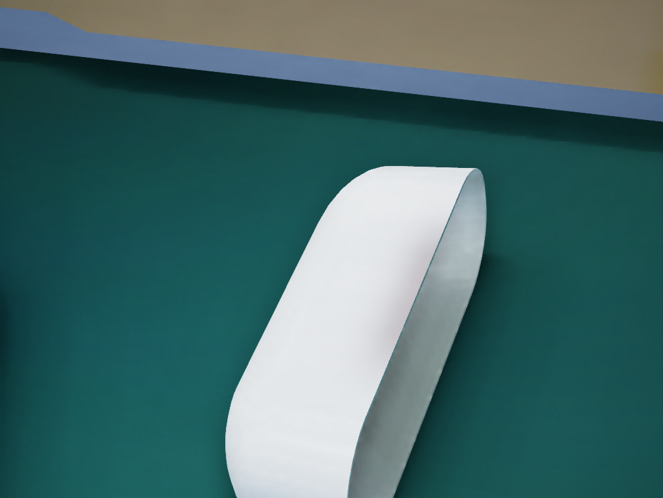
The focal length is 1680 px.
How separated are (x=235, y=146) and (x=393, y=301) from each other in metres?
0.115

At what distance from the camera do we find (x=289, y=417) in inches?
14.19

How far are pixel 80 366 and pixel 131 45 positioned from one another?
12.4cm

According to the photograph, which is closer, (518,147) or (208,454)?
(208,454)

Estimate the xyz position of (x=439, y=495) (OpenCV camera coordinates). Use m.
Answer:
(0.025, 0.057, 0.386)

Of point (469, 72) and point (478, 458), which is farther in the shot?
point (469, 72)

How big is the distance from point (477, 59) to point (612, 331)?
94 mm

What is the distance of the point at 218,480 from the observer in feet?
1.290

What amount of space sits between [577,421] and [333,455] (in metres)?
0.075

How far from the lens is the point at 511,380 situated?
41.0cm

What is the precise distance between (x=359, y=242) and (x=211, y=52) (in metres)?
0.125

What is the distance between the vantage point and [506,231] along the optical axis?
17.63 inches

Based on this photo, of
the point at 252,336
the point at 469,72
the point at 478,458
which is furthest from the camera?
the point at 469,72

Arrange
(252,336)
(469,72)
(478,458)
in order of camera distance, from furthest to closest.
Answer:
(469,72) > (252,336) > (478,458)

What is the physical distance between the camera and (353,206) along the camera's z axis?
40.8cm

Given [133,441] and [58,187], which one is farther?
[58,187]

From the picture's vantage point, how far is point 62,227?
0.460 metres

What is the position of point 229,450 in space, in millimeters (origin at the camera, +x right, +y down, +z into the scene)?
(-22, 44, 367)

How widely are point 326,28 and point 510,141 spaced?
0.205ft

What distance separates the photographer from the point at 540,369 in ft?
1.352

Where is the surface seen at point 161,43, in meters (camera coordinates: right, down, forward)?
(-0.051, -0.062, 0.503)

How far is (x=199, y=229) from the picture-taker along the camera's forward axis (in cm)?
45.6

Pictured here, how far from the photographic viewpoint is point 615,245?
44.2cm
